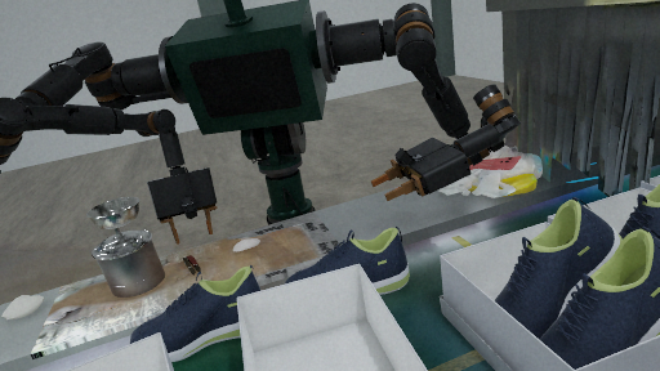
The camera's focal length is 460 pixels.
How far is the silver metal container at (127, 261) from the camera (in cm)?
104.7
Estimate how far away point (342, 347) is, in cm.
80.4
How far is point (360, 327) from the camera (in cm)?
84.4
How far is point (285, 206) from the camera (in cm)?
130.1
